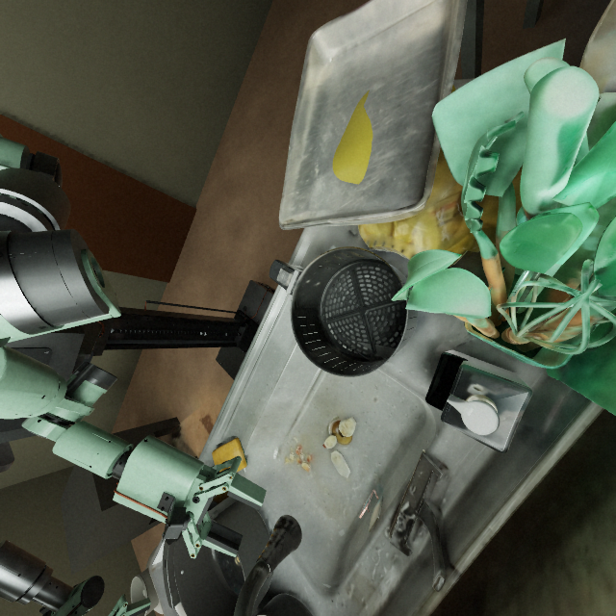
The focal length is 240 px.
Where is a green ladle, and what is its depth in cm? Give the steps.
Position in the image: (463, 298)
Edge pixels: (454, 315), (469, 271)
Size in the image = sqrt((469 - 454)**2 + (315 - 271)**2) = 46 px
Real size ~ 2.6 cm
Distance from the camera = focal length * real size / size in the image = 240 * 2.6 / 46 = 13.6 cm
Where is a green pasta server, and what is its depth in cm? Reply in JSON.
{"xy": [477, 160], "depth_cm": 16.5}
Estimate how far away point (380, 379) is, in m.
0.57
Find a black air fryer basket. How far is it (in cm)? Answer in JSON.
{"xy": [312, 303], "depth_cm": 52.8}
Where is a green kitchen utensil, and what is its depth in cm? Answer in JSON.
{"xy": [570, 97], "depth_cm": 10.4}
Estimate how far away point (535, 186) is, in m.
0.15
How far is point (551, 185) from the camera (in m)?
0.15
